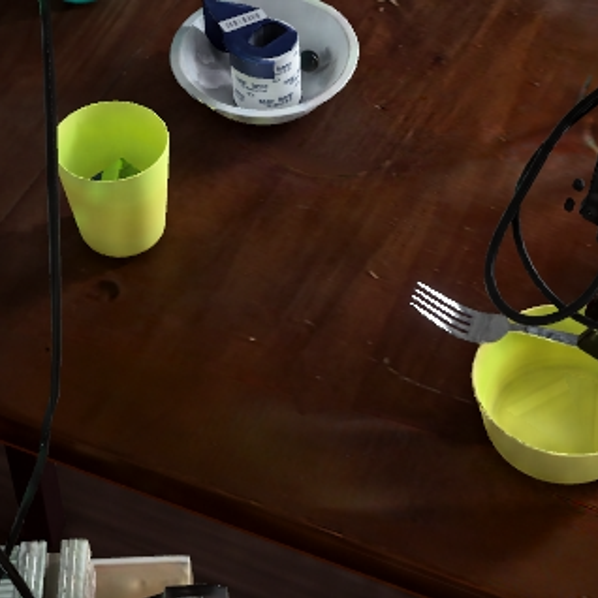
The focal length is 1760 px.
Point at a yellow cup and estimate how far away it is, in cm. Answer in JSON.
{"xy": [128, 132], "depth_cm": 118.9}
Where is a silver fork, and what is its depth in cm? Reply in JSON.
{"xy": [482, 322], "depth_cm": 110.2}
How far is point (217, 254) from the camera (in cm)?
120.1
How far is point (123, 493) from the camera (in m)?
2.003
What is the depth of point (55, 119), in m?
0.714
